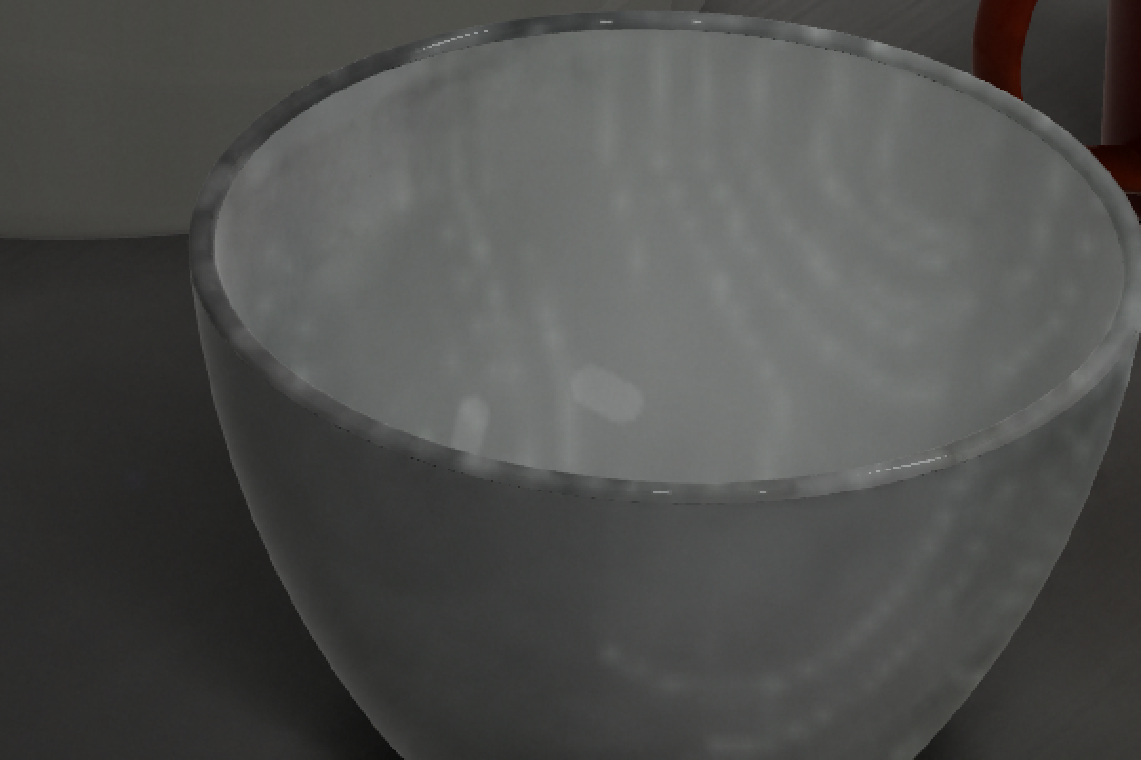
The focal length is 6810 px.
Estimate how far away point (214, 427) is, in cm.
102.3
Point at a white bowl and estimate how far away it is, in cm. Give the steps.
Position in the image: (705, 528)
Edges: (209, 385), (1127, 385)
Span in pixels = 1127 - 209 = 918 px
Physical span ≈ 12.2 cm
Distance = focal length · physical span / span in pixels = 6810 · 12.2 / 918 = 90.5 cm
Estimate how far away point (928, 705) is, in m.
0.922
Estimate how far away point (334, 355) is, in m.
0.967
